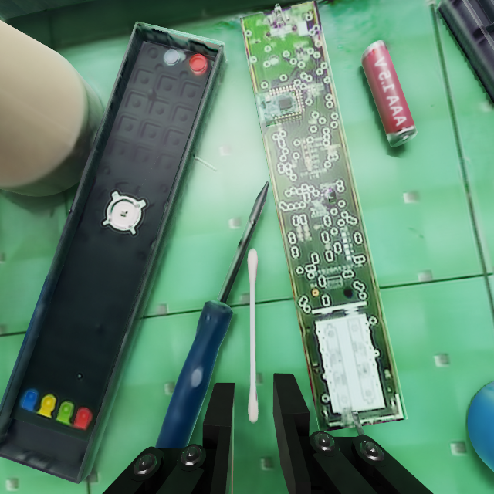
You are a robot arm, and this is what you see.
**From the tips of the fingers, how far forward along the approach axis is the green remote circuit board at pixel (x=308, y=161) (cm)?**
2.1

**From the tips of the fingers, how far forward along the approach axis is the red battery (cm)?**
1.4

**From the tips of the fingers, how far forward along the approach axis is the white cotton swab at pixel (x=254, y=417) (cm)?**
1.2

